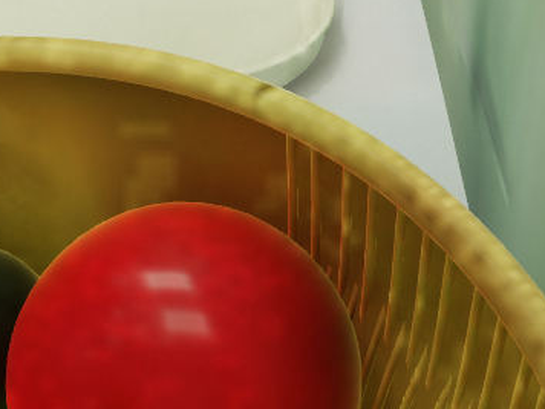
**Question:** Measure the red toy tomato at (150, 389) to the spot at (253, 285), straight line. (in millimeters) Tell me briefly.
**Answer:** Best guess: 26 mm.

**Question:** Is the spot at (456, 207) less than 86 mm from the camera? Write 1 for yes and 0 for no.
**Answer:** 0

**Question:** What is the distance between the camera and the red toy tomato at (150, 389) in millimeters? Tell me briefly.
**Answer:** Roughly 171 mm from the viewpoint.

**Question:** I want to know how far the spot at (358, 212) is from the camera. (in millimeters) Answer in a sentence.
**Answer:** It's about 194 mm away.

